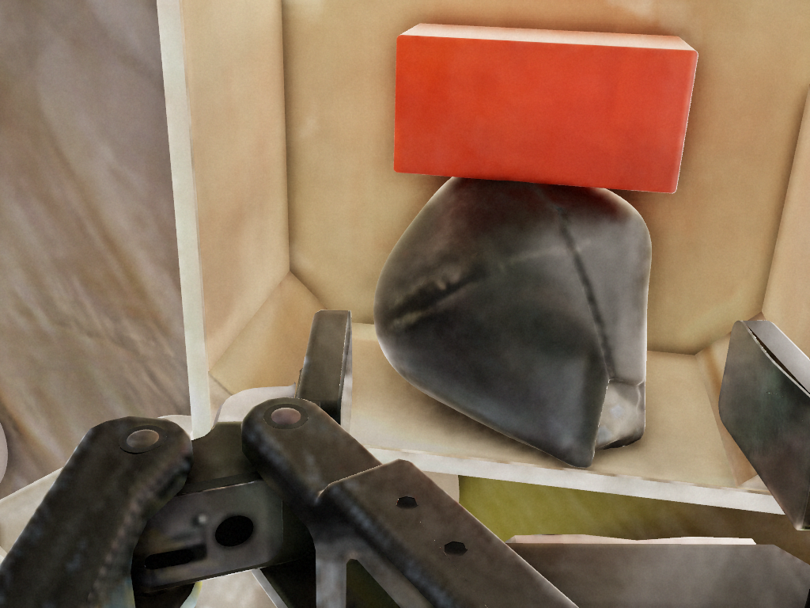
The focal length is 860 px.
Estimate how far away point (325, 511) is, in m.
0.098
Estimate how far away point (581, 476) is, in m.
0.172
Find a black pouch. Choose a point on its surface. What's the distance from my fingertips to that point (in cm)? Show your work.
Where the fingertips would meet: pixel (532, 337), depth ≈ 17.3 cm
Black pouch: pixel (525, 299), depth ≈ 16.7 cm
Forward = object depth - fingertip depth = 16.7 - 17.3 = -0.6 cm
Right of the fingertips ≈ -0.2 cm
Down from the fingertips ≈ -0.8 cm
Total distance = √(forward² + right² + down²) = √((-0.6)² + (-0.2)² + (-0.8)²) = 1.0 cm
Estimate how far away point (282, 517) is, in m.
0.119
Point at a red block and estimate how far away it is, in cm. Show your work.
Pixel: (593, 88)
Edges: (395, 94), (688, 115)
Size in pixels = √((688 - 395)² + (115 - 94)²) = 294 px
Physical size ≈ 5.9 cm
Distance from the camera = focal length · physical size / size in pixels = 860 · 5.9 / 294 = 17.3 cm
